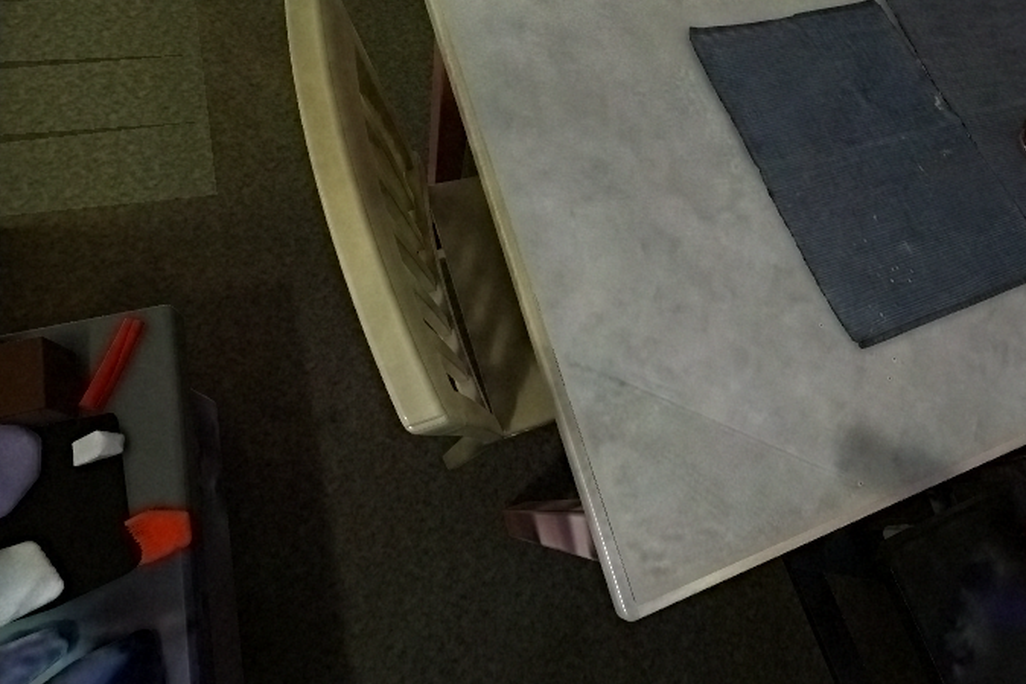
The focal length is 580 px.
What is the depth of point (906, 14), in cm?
84.4
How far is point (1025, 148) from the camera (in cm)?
77.8
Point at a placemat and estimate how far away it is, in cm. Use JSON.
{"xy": [985, 40], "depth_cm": 86.0}
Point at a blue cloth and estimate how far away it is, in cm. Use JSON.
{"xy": [853, 217], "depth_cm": 67.3}
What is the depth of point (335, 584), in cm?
106.2
